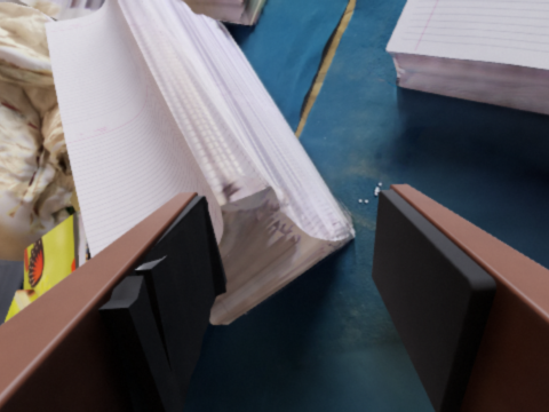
Query: depth of point (292,71)
Answer in a sentence.
Result: The camera is separated from point (292,71) by 542mm.
Query: Distance of point (7,372) relative to point (344,378)? Answer in a sentence.
Result: The estimated distance from point (7,372) to point (344,378) is 460mm.
Query: How far into the scene is point (395,55), counting from the camera? Answer in a sentence.
Result: The camera is separated from point (395,55) by 344mm.
Query: What depth does the camera see point (69,260) at? Answer in a sentence.
Result: Point (69,260) has a depth from the camera of 531mm.
